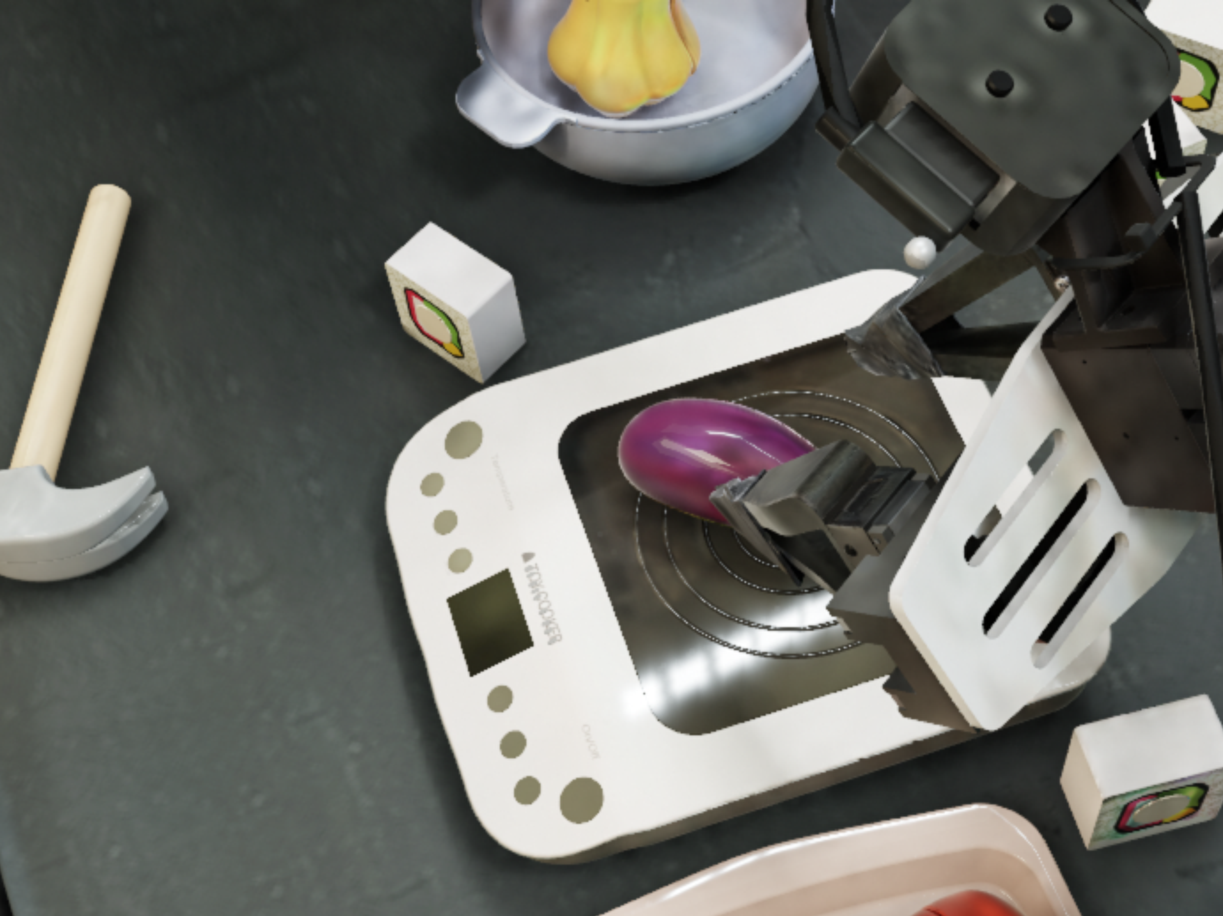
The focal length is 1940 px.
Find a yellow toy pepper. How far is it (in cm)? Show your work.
Location: (630, 69)
Edge pixels: (547, 58), (691, 58)
Span in the image = 691 - 547 = 144 px
Real span: about 5.0 cm
Depth = focal length * real span / span in the image = 1940 * 5.0 / 144 = 67.4 cm
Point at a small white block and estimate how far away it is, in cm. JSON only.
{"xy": [1142, 791], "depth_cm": 50.7}
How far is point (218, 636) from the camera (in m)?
0.60
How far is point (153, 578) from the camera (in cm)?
61.4
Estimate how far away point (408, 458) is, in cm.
59.7
